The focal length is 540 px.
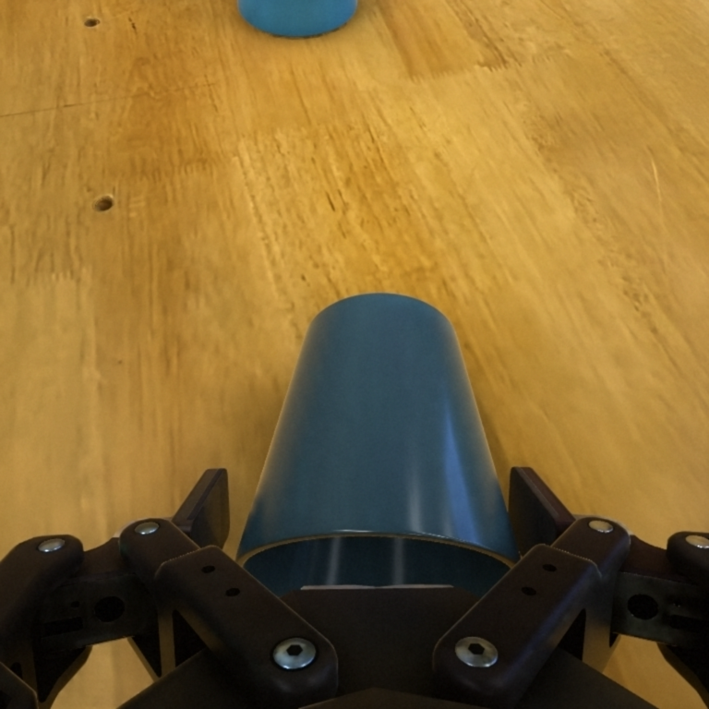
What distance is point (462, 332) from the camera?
232mm

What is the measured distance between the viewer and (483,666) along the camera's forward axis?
0.073 meters

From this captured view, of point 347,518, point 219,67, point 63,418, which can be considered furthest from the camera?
point 219,67

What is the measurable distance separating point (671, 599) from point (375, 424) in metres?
0.073

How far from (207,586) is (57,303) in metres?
0.190

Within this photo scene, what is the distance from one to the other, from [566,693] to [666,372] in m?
0.183

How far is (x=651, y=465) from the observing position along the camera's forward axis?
205 mm

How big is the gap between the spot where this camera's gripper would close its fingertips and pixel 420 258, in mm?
116

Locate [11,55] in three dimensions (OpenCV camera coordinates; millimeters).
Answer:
(-204, -178, 322)

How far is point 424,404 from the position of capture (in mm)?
144

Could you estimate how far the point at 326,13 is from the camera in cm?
32.9

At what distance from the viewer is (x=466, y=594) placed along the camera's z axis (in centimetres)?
9.9

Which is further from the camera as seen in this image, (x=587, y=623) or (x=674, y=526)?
(x=674, y=526)

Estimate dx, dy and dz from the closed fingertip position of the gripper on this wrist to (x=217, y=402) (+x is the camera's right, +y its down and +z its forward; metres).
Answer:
(-0.059, -0.022, 0.037)

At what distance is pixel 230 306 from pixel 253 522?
12.2 centimetres

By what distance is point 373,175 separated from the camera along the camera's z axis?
0.278m

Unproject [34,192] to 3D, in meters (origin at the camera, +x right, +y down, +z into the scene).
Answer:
(-0.159, -0.080, 0.268)

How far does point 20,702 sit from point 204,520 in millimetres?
66

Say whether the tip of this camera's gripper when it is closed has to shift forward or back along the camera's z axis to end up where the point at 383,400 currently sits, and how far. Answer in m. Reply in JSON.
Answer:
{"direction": "back", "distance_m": 0.036}

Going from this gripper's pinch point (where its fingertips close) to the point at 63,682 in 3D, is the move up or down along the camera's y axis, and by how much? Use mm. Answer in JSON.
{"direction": "down", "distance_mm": 25}

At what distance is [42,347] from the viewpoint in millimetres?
225

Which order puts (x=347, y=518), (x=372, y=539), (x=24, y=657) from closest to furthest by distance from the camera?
(x=24, y=657) → (x=347, y=518) → (x=372, y=539)

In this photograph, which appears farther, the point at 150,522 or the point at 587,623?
the point at 150,522

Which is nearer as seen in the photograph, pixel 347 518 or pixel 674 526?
pixel 347 518

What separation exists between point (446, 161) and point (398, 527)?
0.725 feet

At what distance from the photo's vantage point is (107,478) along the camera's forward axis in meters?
0.199

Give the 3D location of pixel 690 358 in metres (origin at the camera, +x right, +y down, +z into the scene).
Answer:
(0.142, 0.002, 0.228)
